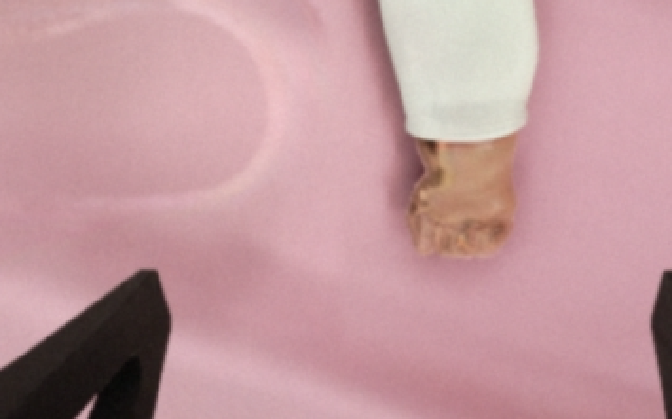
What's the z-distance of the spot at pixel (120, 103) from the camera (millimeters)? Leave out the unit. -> 329
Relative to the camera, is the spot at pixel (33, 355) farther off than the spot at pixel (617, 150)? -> No.
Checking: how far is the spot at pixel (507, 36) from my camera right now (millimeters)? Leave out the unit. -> 239
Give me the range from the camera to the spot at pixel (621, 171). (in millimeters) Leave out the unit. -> 282
